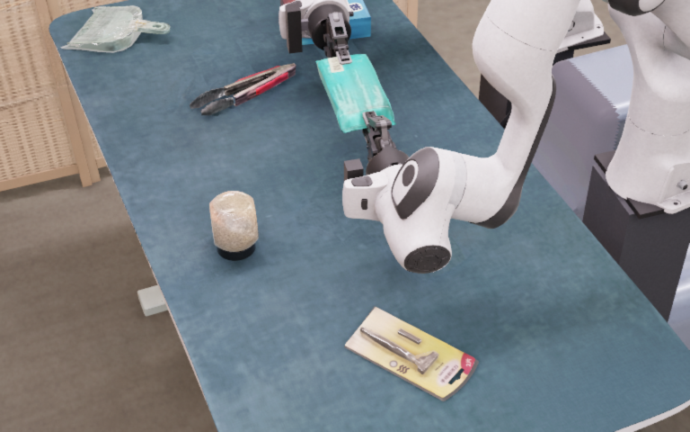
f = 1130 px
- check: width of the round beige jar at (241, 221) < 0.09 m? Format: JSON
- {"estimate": true}
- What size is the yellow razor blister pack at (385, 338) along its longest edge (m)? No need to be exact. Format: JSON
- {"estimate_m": 0.2}
